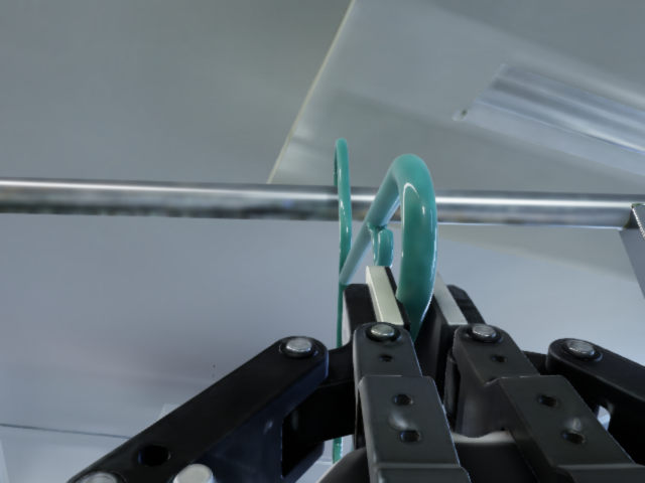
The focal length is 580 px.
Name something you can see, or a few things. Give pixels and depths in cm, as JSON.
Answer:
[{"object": "green clothes hanger", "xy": [419, 256], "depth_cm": 13.4}]

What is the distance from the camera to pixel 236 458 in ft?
0.313

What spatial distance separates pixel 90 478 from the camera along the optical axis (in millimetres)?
81

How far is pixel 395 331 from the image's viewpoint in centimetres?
12.2

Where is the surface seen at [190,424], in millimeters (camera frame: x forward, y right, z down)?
(94, -21, 29)

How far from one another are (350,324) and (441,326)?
0.022 m

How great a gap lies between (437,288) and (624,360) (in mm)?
47

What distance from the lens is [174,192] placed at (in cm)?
39.2

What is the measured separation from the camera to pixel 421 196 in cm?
13.6

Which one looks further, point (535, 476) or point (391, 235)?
point (391, 235)

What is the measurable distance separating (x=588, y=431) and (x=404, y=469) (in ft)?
0.105

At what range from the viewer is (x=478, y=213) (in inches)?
15.91

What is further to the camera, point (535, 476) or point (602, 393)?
point (602, 393)

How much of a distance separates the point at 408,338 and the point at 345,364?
0.047 feet

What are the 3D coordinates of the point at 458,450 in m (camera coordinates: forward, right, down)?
(0.091, 0.021, 0.033)

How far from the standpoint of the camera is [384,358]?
11.5 cm

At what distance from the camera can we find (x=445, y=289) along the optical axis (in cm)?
14.9

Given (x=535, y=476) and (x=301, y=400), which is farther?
(x=301, y=400)
